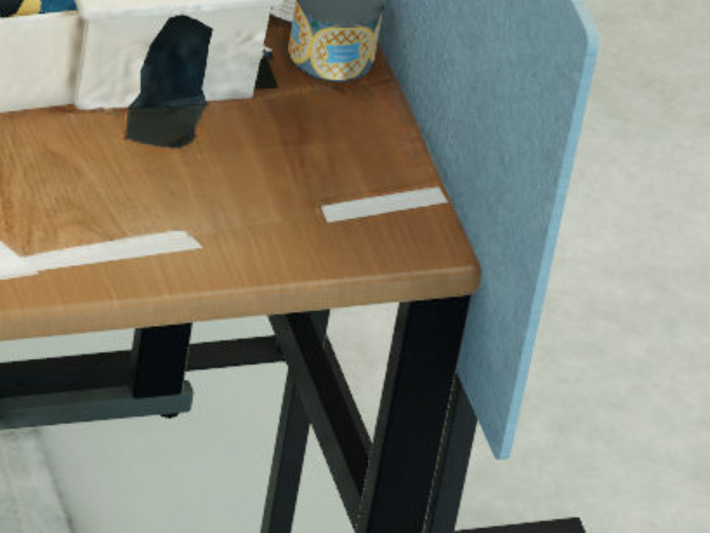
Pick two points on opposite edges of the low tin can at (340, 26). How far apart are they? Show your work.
Real span ≈ 6.2 cm
Endpoints: (293, 19), (378, 33)
Apparent span = √((378 - 293)² + (33 - 19)²) = 86 px
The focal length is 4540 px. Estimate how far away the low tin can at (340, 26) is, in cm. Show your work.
Depth = focal length × real span / apparent span = 4540 × 6.2 / 86 = 327.3 cm
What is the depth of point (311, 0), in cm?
331.0
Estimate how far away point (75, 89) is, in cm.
326.2
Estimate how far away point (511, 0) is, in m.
3.085
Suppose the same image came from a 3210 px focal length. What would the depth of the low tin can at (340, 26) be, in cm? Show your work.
Depth = focal length × real span / apparent span = 3210 × 6.2 / 86 = 231.4 cm
